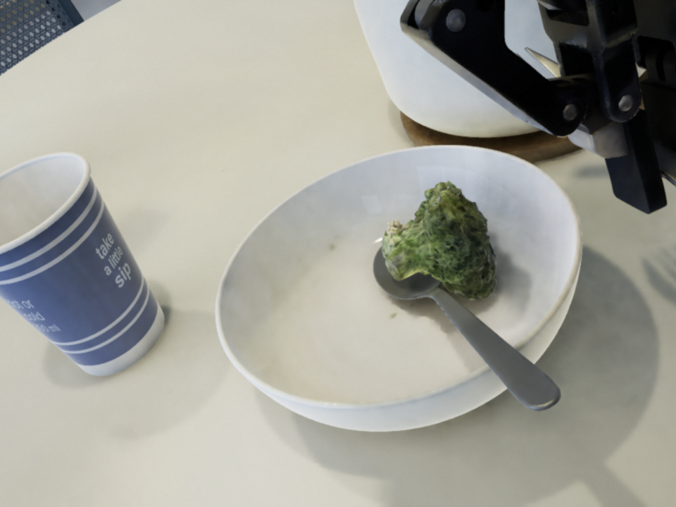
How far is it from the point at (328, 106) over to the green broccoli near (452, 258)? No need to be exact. Around 30 centimeters.
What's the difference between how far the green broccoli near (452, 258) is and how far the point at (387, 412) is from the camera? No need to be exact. 5 centimeters behind.
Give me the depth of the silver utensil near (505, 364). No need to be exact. Looks like 25 centimeters.
